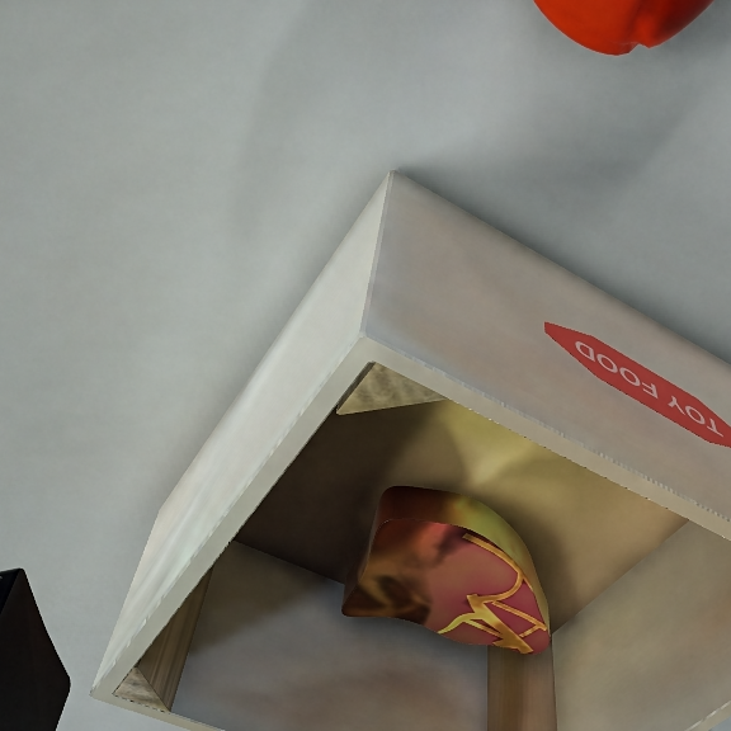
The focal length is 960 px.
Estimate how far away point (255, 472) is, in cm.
18.1
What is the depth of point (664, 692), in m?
0.25
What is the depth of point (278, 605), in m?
0.27
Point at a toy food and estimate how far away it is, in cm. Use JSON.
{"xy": [468, 574], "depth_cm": 26.9}
